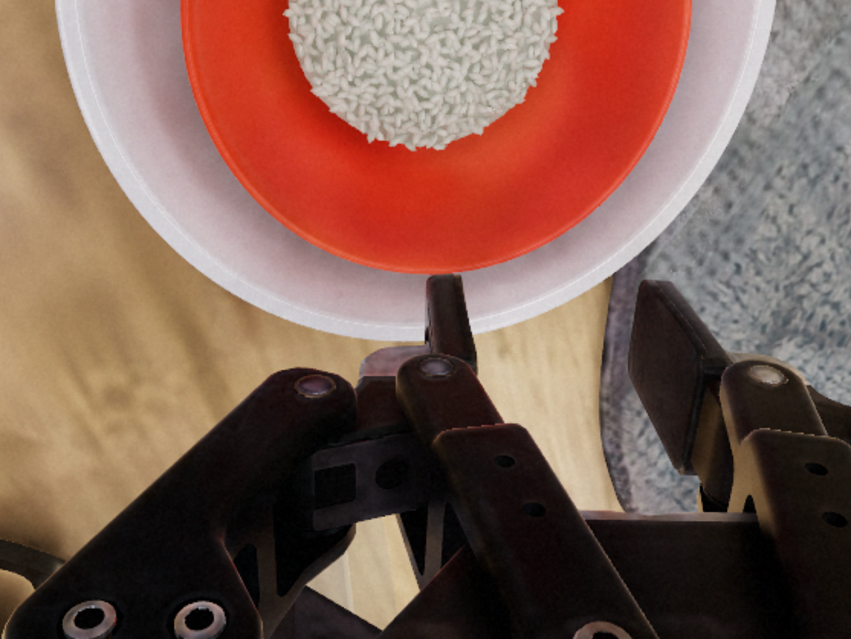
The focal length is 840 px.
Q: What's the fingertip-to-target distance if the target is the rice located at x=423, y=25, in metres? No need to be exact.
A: Approximately 0.08 m.
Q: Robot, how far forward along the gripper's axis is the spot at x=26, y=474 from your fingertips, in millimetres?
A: Still 68 mm.
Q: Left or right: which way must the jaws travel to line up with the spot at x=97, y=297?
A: Easy: left.
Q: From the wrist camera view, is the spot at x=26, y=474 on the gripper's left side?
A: Yes.
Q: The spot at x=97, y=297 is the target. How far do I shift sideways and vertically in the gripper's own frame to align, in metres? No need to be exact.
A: Move 0.12 m to the left and 0.03 m down.
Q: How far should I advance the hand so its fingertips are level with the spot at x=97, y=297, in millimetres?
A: That'd be 70 mm.
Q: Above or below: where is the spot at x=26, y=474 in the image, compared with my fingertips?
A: In the image, the spot at x=26, y=474 is below the fingertips.
